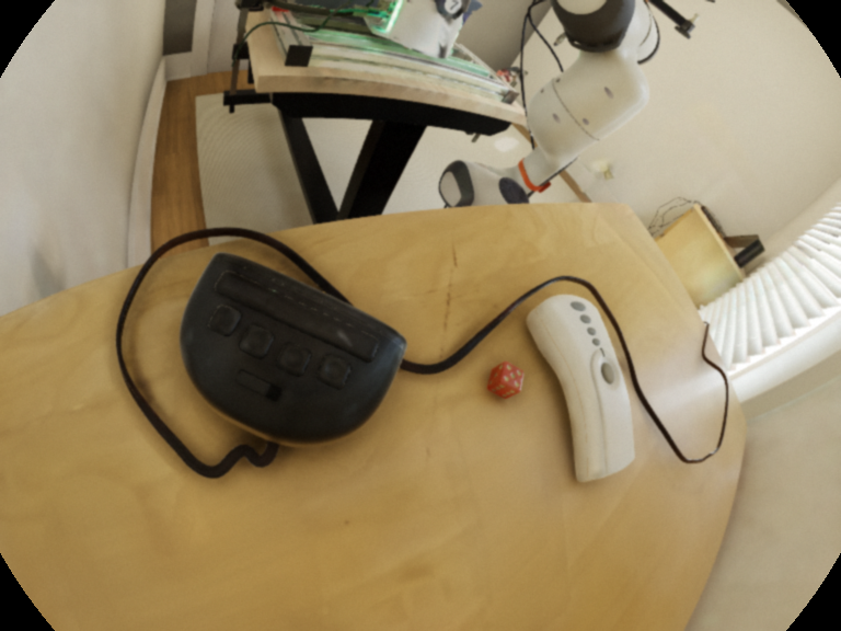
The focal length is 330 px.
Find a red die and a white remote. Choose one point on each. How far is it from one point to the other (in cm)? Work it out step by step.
Red die: at (508, 377), depth ~ 18.1 cm
White remote: at (610, 426), depth ~ 17.4 cm
Offset in the image plane ~ 7.5 cm
Depth offset = 18.1 - 17.4 = 0.7 cm
Total distance = sqrt(offset in the image plane**2 + depth offset**2) = sqrt(7.5**2 + 0.7**2) = 7.5 cm
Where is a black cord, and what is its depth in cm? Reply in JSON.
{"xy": [256, 459], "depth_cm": 12.0}
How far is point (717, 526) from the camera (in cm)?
22.3
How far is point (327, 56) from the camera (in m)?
0.411
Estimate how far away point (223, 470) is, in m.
0.113
